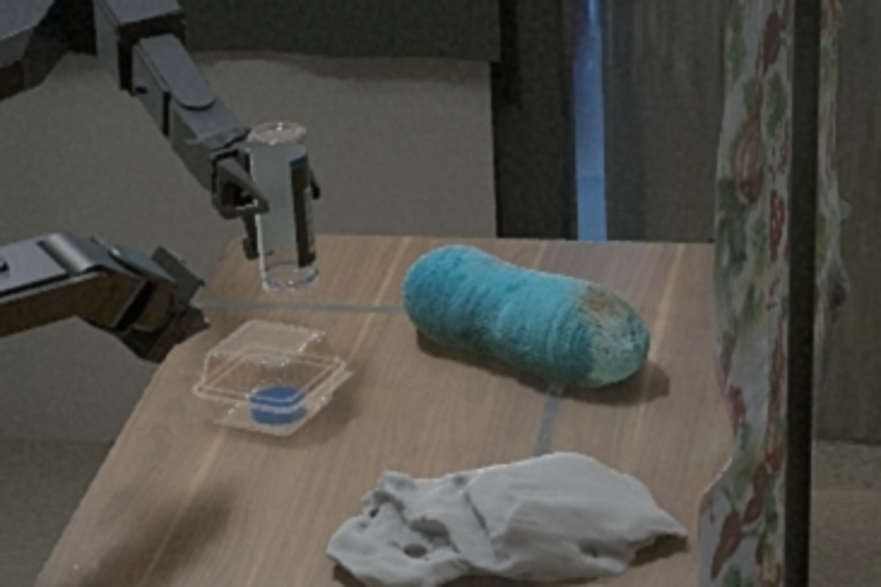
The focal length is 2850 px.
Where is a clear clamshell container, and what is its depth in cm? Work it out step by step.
Location: (280, 362)
Endpoints: (214, 420), (324, 332)
Size in the image = sqrt((324 - 214)^2 + (420 - 332)^2) = 141 px
True size: about 15.4 cm
Depth = focal length * true size / size in the image = 2850 * 15.4 / 141 = 311.3 cm
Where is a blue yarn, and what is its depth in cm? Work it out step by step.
Location: (470, 304)
Endpoints: (512, 362), (539, 271)
Size in the image = sqrt((539 - 512)^2 + (362 - 271)^2) = 95 px
True size: about 10.8 cm
Depth = focal length * true size / size in the image = 2850 * 10.8 / 95 = 324.0 cm
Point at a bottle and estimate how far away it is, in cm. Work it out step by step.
Location: (282, 193)
Endpoints: (276, 122), (291, 295)
Size in the image = sqrt((291 - 276)^2 + (295 - 122)^2) = 174 px
True size: about 18.7 cm
Depth = focal length * true size / size in the image = 2850 * 18.7 / 174 = 306.3 cm
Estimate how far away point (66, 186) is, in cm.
482.6
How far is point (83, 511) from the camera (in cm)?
297.6
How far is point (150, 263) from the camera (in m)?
2.829
